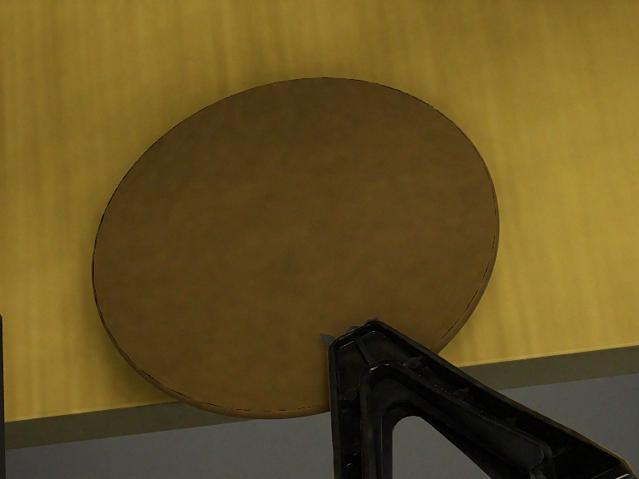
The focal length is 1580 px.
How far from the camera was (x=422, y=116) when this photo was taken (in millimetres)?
390

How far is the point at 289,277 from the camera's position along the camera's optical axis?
368 millimetres

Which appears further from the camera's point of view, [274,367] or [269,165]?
[269,165]

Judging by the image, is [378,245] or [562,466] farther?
[378,245]

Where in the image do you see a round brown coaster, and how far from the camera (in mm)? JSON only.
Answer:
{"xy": [220, 318], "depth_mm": 365}

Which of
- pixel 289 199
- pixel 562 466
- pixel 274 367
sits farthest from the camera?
pixel 289 199

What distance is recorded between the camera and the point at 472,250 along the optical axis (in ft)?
1.191

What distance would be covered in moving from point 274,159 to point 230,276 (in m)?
0.036

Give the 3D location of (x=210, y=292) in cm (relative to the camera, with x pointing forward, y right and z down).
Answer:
(37.0, -2.6, 1.2)

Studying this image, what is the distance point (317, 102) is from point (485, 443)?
10.9 centimetres

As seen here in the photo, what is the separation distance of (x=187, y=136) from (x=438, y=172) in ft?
0.219

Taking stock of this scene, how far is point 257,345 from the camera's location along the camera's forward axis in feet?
1.178

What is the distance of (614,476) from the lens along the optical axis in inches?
11.72

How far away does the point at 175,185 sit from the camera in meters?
0.392

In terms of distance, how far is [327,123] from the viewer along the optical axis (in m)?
0.394

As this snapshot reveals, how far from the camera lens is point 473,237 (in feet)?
1.198

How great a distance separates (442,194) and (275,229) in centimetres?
4.1

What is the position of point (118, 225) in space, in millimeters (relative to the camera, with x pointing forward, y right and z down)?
(388, -49, -3)
